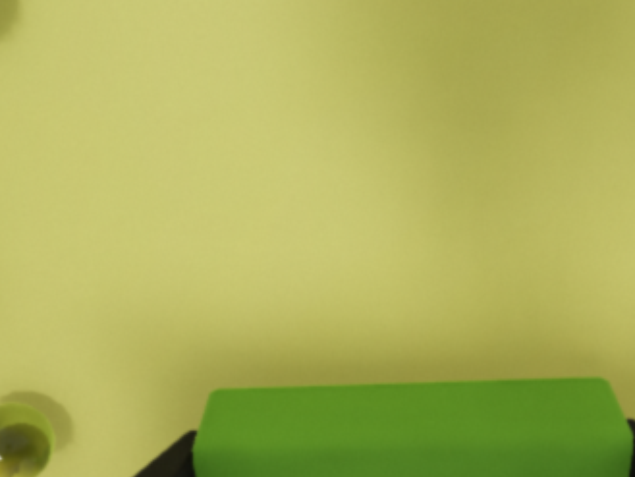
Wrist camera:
1. distance camera the green block located at column 473, row 466
Give it in centimeters.
10.0
2. What's the range from the camera to the point at column 166, row 344, in centimeters?
12.4
3. Which is more close to camera, the point at column 583, row 41 or the point at column 114, row 406?
point at column 583, row 41
4. Checking: how far is the point at column 82, row 228 from my camera right now, in centimeters?
11.6
5. What's the z-distance of the point at column 147, row 178 from the camera, in centimeters?
11.1
6. I'm checking: the point at column 300, row 22 further than 20 cm from the camera? Reply YES or NO.
NO.
7. Estimate depth: the point at column 184, row 445. Give it in centimeters.
10.6
